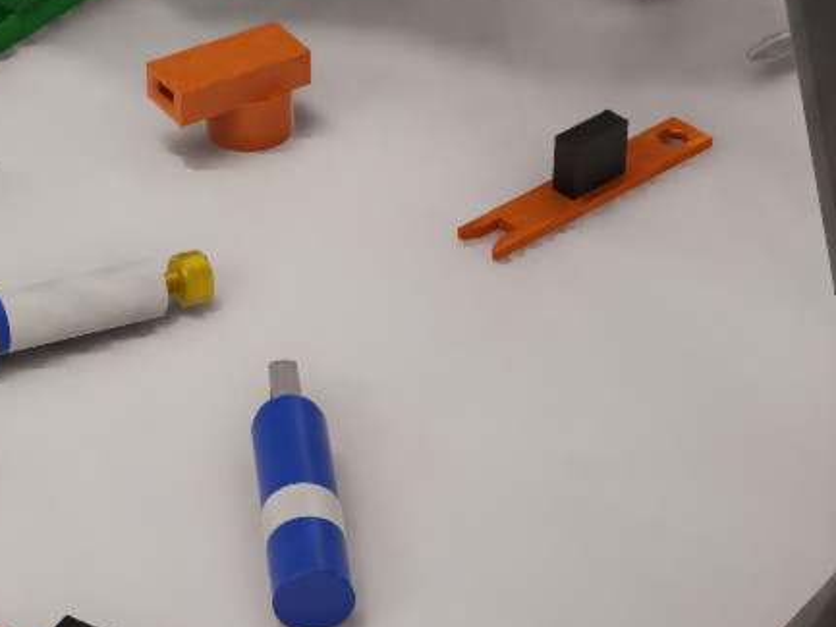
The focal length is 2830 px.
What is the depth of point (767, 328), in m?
0.62
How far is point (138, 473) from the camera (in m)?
0.59
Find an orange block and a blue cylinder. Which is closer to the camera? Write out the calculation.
Orange block: pixel (238, 74), depth ≈ 68.2 cm
Blue cylinder: pixel (292, 496), depth ≈ 55.8 cm
Depths: 55.8 < 68.2
Closer: blue cylinder
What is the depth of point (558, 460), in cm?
58.9
